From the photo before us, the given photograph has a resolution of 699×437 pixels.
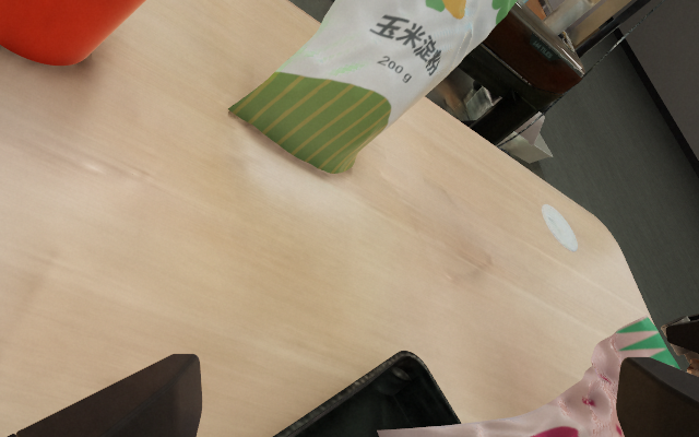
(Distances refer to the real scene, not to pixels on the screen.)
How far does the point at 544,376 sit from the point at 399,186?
9.43 inches

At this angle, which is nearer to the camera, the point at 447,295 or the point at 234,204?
the point at 234,204

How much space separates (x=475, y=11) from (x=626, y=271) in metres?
0.662

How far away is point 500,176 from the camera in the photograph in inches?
35.58

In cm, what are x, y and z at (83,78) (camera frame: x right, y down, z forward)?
(-18.1, -9.5, 46.3)

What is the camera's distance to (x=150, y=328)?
38.8cm

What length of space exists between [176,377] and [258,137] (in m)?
0.482

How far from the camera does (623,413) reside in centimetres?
10.7

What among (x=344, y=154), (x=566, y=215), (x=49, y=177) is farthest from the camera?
(x=566, y=215)

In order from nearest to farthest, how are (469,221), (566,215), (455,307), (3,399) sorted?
(3,399), (455,307), (469,221), (566,215)

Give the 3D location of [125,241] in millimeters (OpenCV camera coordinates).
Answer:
(-135, 14, 410)

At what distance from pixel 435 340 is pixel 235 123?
0.812ft

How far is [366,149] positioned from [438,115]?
0.713ft

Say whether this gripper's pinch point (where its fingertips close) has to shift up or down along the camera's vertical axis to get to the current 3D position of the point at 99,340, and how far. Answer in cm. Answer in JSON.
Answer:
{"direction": "down", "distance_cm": 3.7}

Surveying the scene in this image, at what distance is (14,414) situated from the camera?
0.311 metres

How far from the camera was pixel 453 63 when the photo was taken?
0.573 m

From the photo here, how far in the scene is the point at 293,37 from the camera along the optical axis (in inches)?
27.97

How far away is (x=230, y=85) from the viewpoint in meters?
0.581

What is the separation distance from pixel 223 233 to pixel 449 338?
236 millimetres

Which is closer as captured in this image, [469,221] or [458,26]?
[458,26]

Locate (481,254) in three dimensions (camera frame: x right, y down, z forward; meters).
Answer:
(0.142, 0.038, 0.735)

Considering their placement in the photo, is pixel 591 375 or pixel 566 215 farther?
pixel 566 215

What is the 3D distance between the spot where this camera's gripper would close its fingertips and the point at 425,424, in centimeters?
39.5

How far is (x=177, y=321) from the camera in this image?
40.4cm

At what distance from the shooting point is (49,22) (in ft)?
1.350

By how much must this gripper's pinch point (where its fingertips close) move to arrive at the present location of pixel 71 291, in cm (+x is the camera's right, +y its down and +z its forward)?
(-15.9, 1.2, 25.6)

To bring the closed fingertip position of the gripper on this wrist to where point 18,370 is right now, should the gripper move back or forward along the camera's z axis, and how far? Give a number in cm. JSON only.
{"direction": "forward", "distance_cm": 21.3}
